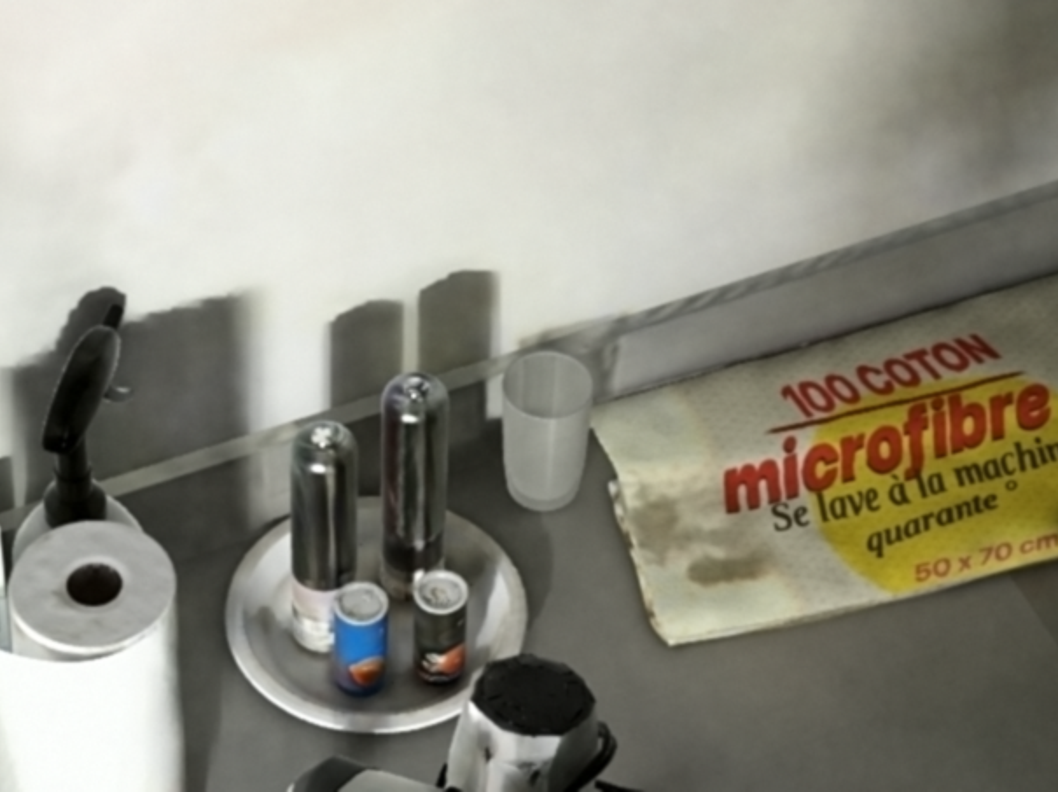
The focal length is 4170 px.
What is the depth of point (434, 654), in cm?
312.7
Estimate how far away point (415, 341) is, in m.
3.215
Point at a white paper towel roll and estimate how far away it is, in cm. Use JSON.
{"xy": [125, 724], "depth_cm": 286.9}
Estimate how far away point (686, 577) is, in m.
3.226
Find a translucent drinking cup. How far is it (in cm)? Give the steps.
Pixel: (542, 478)
Edges: (548, 351), (548, 510)
Apparent size = 510 - 351 = 159 px
Physical size ≈ 13.0 cm
Depth = focal length * physical size / apparent size = 4170 * 13.0 / 159 = 340.9 cm
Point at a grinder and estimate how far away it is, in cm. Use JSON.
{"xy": [406, 432], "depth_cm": 307.8}
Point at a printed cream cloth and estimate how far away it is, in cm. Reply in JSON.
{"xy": [910, 406], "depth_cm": 334.3}
